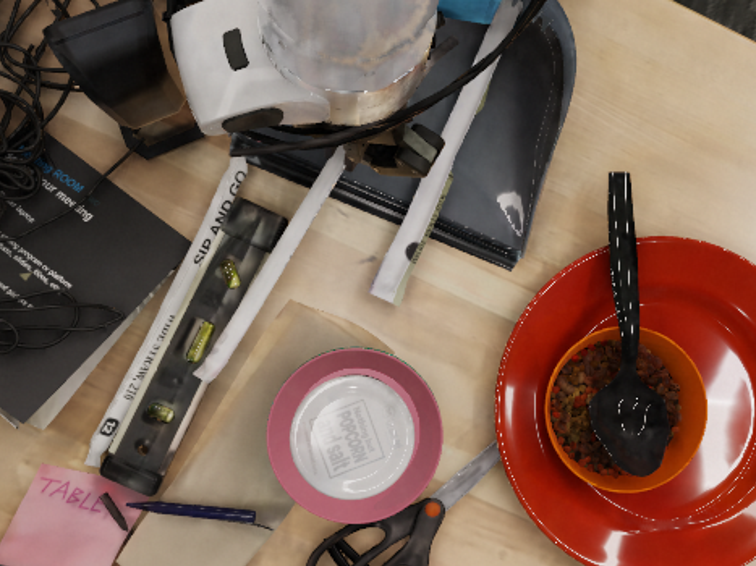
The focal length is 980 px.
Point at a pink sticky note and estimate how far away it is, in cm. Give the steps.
Pixel: (57, 524)
Edges: (21, 503), (116, 553)
Size in the image = √((116 - 21)² + (553 - 503)²) = 107 px
Physical size ≈ 7.6 cm
Depth = focal length · physical size / size in the image = 980 · 7.6 / 107 = 69.6 cm
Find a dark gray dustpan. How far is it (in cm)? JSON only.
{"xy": [520, 136], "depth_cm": 75.5}
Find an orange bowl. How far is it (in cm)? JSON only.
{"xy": [692, 406], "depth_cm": 72.3}
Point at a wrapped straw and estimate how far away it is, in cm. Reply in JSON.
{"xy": [274, 272], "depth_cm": 67.6}
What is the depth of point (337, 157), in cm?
68.9
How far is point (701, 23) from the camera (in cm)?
78.5
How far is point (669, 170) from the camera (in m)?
0.771
